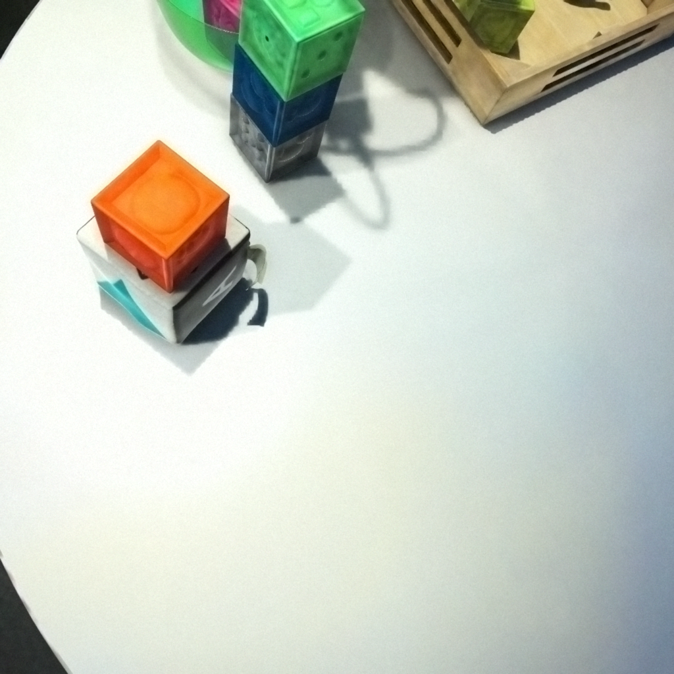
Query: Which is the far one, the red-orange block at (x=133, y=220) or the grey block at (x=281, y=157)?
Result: the grey block
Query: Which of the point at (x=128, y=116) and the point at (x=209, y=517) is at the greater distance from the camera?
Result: the point at (x=128, y=116)
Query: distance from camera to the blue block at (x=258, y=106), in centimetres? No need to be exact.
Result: 43 centimeters
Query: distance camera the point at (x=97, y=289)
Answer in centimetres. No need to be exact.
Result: 44 centimeters
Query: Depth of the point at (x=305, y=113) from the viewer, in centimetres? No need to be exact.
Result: 43 centimeters
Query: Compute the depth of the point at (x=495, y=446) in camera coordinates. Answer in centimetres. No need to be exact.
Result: 47 centimeters
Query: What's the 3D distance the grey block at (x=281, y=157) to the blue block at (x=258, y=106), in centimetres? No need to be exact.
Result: 5 centimeters
